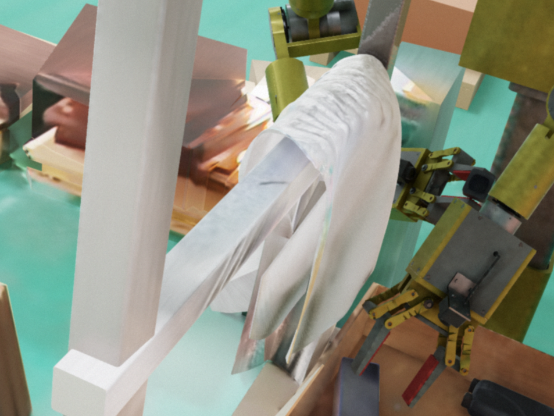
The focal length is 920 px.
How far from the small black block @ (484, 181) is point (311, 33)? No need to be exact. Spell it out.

Fifty-three centimetres.

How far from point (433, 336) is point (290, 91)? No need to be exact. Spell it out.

Fifty centimetres.

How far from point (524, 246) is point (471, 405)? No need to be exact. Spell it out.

Twenty-two centimetres.

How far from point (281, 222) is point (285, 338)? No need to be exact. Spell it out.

Sixteen centimetres.

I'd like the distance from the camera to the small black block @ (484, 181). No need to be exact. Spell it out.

One hundred ten centimetres.

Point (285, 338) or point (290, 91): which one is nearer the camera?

Point (285, 338).

